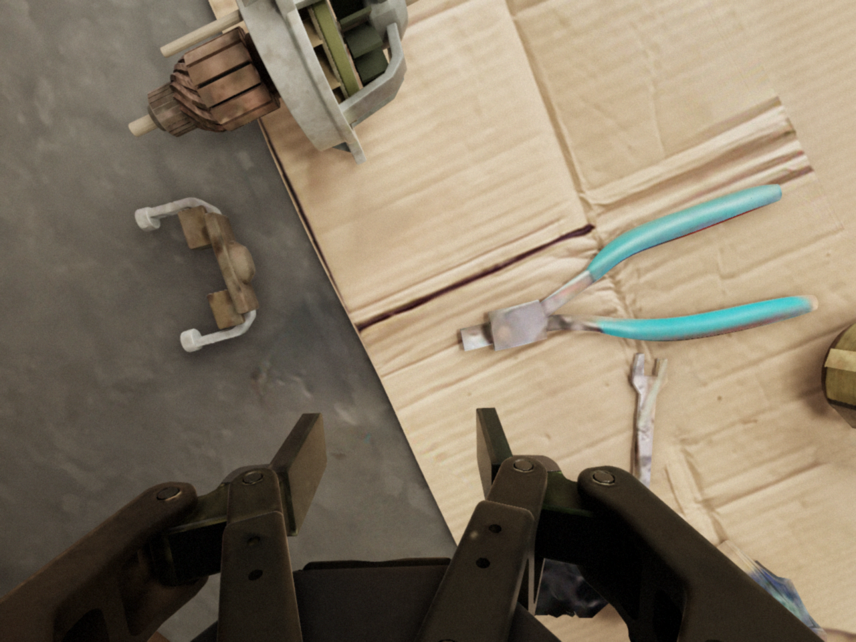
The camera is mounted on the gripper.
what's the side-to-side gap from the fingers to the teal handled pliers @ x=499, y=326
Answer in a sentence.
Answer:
The left-right offset of the teal handled pliers @ x=499, y=326 with respect to the end effector is 5.9 cm to the right.
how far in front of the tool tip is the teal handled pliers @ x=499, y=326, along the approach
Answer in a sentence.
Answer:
Depth-wise, along the approach, the teal handled pliers @ x=499, y=326 lies in front of the fingers by 14.5 cm.
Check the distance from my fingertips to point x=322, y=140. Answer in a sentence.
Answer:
The distance separating point x=322, y=140 from the fingertips is 16.4 cm.
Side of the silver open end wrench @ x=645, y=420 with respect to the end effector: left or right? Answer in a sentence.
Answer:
For alignment with the silver open end wrench @ x=645, y=420, the direction of travel is right.
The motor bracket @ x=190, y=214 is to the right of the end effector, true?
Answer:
nope
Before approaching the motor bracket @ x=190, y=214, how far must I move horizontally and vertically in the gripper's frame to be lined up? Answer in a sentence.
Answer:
Aligning the claw with the motor bracket @ x=190, y=214 in the gripper frame takes 14.4 cm to the left and 7.9 cm up.
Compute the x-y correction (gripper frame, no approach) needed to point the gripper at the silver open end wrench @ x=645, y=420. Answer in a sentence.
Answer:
The sideways and vertical offset from the gripper's axis to the silver open end wrench @ x=645, y=420 is 16.8 cm to the right and 6.7 cm down.
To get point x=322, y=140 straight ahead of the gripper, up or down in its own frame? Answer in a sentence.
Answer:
For pointing at point x=322, y=140, the required vertical shift in the tool frame is up.
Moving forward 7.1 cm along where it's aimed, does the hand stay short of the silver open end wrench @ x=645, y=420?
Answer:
yep
